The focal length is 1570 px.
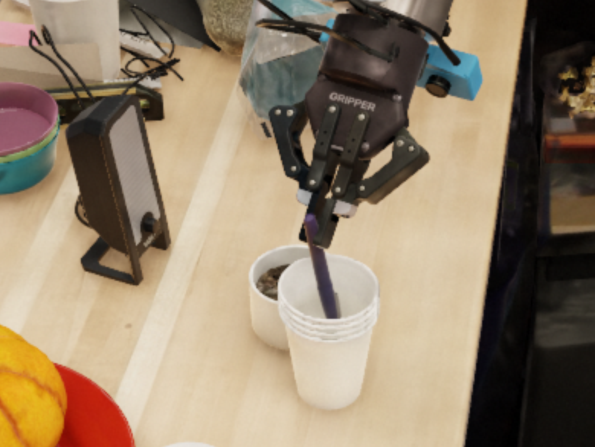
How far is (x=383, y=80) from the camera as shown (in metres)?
1.168

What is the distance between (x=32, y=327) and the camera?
1377mm

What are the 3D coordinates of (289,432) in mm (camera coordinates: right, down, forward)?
(-7, 170, 1273)

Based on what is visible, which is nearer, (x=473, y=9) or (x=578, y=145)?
(x=473, y=9)

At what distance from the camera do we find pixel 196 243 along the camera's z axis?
1461mm

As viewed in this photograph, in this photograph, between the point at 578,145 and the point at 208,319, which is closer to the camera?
the point at 208,319

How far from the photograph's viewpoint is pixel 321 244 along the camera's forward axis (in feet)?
3.888

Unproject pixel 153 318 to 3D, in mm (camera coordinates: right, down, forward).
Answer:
(-127, 84, 1383)

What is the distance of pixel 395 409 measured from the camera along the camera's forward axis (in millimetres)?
1291

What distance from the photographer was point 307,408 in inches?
50.94

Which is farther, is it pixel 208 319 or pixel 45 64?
pixel 45 64

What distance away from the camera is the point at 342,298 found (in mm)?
1289

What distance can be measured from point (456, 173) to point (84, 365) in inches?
16.83

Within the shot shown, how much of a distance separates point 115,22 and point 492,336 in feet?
2.687

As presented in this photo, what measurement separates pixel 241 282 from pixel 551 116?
3.442 feet

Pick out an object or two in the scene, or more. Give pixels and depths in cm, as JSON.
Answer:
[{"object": "purple-blue pen", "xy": [319, 269], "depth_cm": 121.5}]

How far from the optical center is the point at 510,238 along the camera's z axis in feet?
7.271

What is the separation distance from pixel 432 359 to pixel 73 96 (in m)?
0.486
